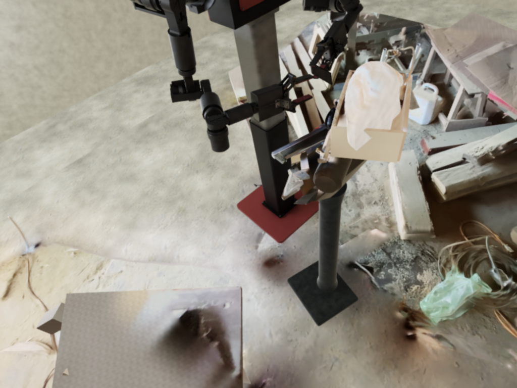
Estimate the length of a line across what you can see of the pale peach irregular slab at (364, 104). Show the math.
Physical span ~ 14.4 cm
Endpoints: (344, 99), (399, 113)
Span in pixels = sqrt((399 - 344)**2 + (113 - 99)**2) = 57 px
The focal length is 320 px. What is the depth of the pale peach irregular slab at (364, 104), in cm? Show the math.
Distance from the camera = focal length * physical span / span in pixels = 320 * 14.4 / 57 = 80.8 cm
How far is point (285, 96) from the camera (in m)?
1.060
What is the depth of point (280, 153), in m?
1.104
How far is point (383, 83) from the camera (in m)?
0.843
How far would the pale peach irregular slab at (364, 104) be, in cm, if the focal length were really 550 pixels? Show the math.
Distance from the camera = focal length * physical span / span in pixels = 550 * 14.4 / 57 = 138.9 cm
